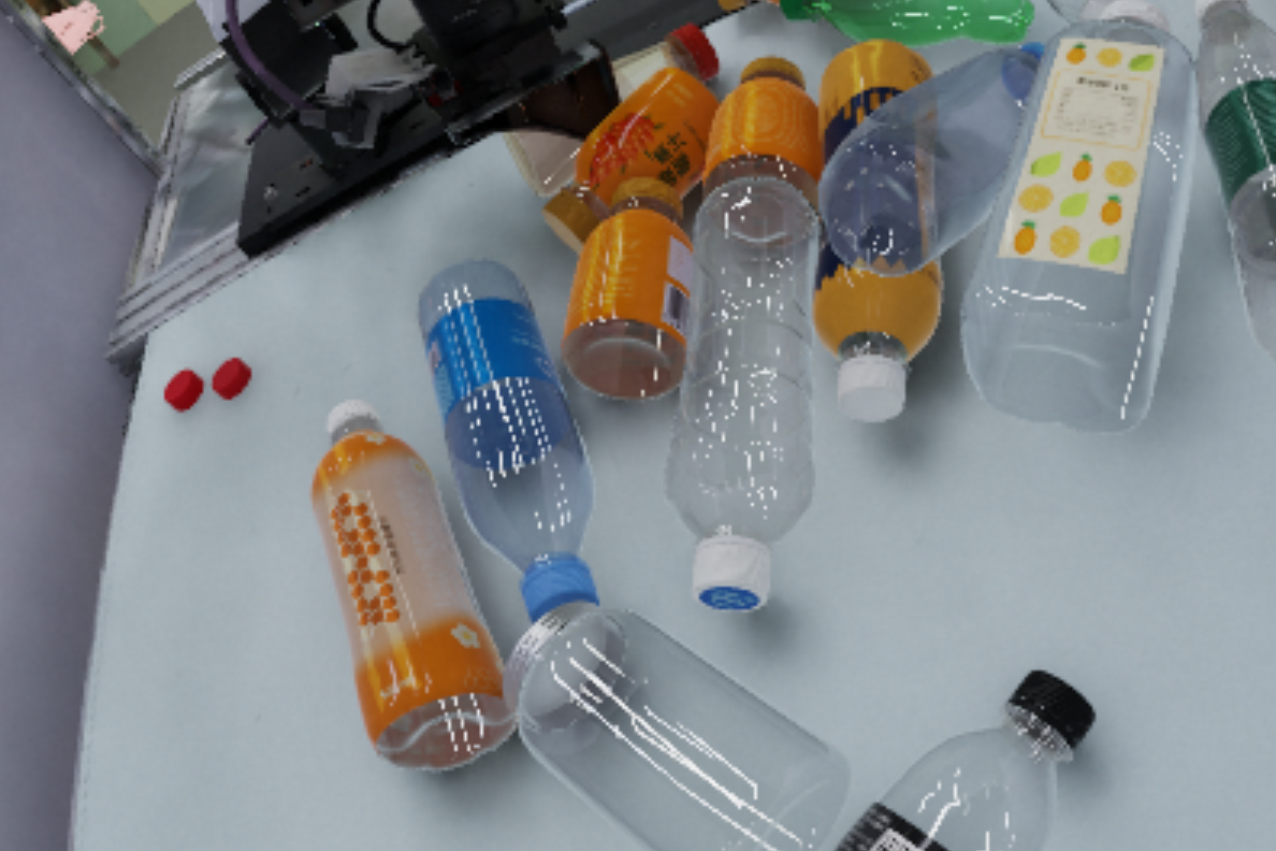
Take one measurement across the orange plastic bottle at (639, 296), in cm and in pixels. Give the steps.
Real size ≈ 5.9 cm
Opposite edges: (570, 291), (689, 300)
Size in pixels = √((689 − 570)² + (300 − 291)²) = 119 px
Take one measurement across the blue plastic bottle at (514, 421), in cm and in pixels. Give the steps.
Real size ≈ 6.2 cm
Opposite edges: (448, 443), (569, 403)
Size in pixels = √((569 − 448)² + (443 − 403)²) = 127 px
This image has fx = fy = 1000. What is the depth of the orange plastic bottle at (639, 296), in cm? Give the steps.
Distance = focal length × real size ÷ size in pixels = 1000 × 5.9 ÷ 119 = 49.6 cm
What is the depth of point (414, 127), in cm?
75.5
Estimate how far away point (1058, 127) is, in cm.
37.4
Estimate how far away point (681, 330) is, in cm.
47.2
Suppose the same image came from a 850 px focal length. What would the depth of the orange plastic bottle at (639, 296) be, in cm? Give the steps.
Distance = focal length × real size ÷ size in pixels = 850 × 5.9 ÷ 119 = 42.1 cm
